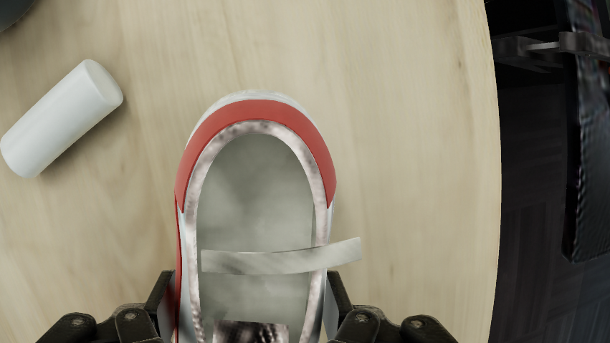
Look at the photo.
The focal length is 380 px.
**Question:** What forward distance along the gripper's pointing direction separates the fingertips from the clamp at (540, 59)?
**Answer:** roughly 0.130 meters

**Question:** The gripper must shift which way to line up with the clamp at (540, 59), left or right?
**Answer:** right

